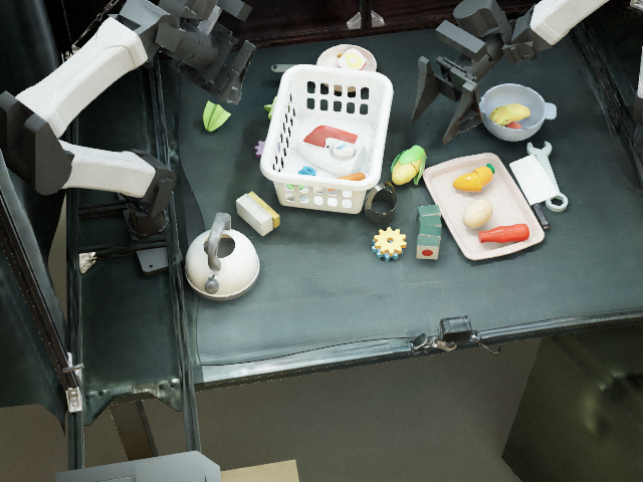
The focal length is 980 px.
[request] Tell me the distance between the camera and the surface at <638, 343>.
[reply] Roughly 1.73 m.
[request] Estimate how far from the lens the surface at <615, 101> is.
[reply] It's about 1.85 m away.
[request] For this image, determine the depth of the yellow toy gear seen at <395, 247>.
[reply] The camera is 1.64 m from the yellow toy gear seen at <395, 247>.
